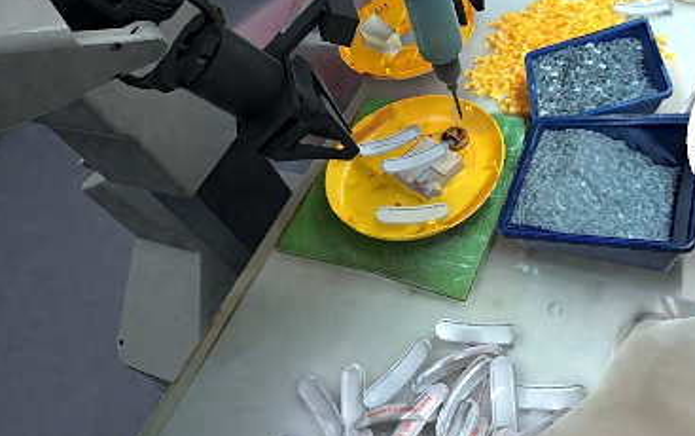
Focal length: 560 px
* **lens-to-spot at (402,137) distance:** 62cm
* **the label strip seen at (383,393) depth (from camera):** 49cm
* **the spot at (158,292) observed depth:** 112cm
* **nearer the camera, the spot at (175,4) or the spot at (137,327):** the spot at (175,4)
* **the spot at (154,292) distance to camera:** 113cm
* **camera-to-spot at (110,84) distance:** 63cm
* **distance from camera to the spot at (548,211):** 48cm
